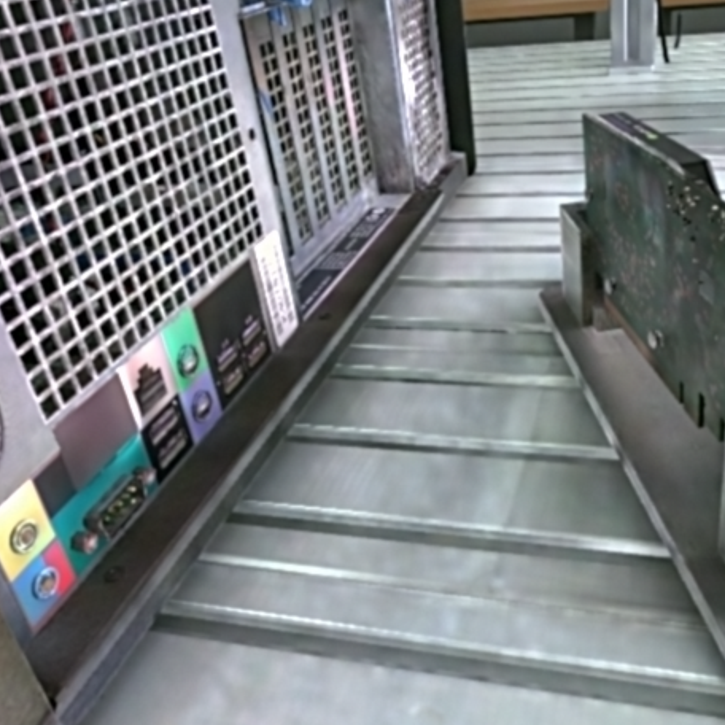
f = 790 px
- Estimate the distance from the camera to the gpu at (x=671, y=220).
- Around 20.1 centimetres.
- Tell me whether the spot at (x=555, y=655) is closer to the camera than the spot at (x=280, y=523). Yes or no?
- yes
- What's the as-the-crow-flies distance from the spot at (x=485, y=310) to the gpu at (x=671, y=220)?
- Just about 13.9 centimetres.
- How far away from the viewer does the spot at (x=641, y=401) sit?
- Looks like 25.0 centimetres.
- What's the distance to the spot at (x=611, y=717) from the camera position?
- Maybe 16.8 centimetres.
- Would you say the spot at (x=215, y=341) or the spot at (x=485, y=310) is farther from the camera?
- The spot at (x=485, y=310) is further away.
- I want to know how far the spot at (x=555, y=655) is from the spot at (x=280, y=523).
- approx 10.3 centimetres
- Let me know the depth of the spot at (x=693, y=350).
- Its depth is about 20.2 centimetres.
